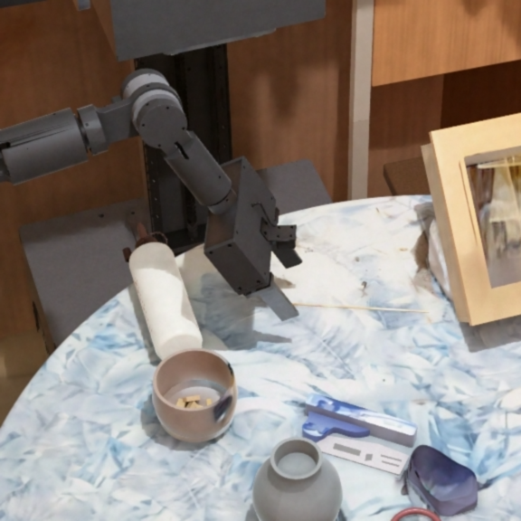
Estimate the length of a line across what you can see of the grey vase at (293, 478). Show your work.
Real span ≈ 9.8 cm
Edge pixels: (254, 478), (340, 478)
Span in the image = 340 - 254 = 86 px
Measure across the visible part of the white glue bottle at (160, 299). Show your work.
Real span ≈ 5.9 cm
Edge pixels: (142, 305), (186, 291)
Span in the image = √((186 - 142)² + (305 - 291)²) = 46 px
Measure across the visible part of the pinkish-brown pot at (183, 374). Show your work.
Real span ≈ 11.5 cm
Edge pixels: (194, 348), (194, 442)
Span in the image = 442 - 348 = 94 px
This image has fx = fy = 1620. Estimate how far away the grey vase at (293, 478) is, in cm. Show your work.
Distance from the camera = focal length × real span / span in the image = 1620 × 9.8 / 86 = 184.6 cm
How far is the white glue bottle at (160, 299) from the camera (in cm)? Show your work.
Distance from the camera = focal length × real span / span in the image = 1620 × 5.9 / 46 = 207.8 cm
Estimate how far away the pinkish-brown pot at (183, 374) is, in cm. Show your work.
Distance from the camera = focal length × real span / span in the image = 1620 × 11.5 / 94 = 198.2 cm
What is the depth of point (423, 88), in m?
3.072
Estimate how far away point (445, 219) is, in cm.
208.2
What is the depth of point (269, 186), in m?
2.902
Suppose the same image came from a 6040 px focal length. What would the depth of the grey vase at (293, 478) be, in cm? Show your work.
Distance from the camera = focal length × real span / span in the image = 6040 × 9.8 / 86 = 688.3 cm
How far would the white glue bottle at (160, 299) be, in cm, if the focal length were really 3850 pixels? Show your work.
Distance from the camera = focal length × real span / span in the image = 3850 × 5.9 / 46 = 493.8 cm
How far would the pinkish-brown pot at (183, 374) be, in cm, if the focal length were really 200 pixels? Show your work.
Distance from the camera = focal length × real span / span in the image = 200 × 11.5 / 94 = 24.5 cm
